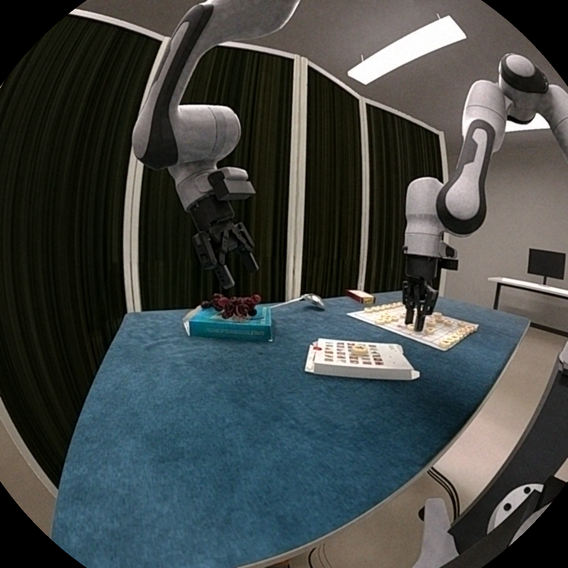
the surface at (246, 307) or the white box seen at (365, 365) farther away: The surface at (246, 307).
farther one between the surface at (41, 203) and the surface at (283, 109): The surface at (283, 109).
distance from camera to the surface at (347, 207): 0.95 metres.
